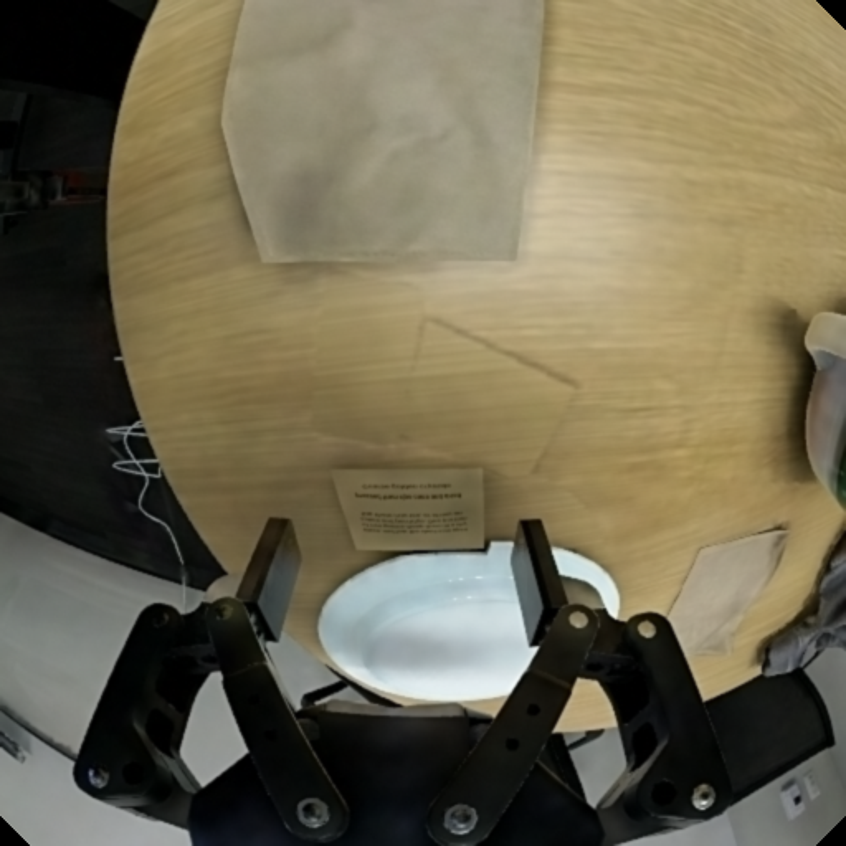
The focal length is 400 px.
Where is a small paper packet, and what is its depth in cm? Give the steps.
Position in the image: (438, 514)
Edge pixels: (342, 510), (483, 508)
Span in pixels = sqrt((483 - 342)**2 + (510 - 508)**2) = 141 px
True span ~ 6.1 cm
Depth = focal length * true span / span in pixels = 400 * 6.1 / 141 = 17.3 cm
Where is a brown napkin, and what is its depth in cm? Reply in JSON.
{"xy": [704, 594], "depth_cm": 21.0}
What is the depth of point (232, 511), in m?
0.174
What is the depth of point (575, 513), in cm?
17.3
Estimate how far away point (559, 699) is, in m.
0.064
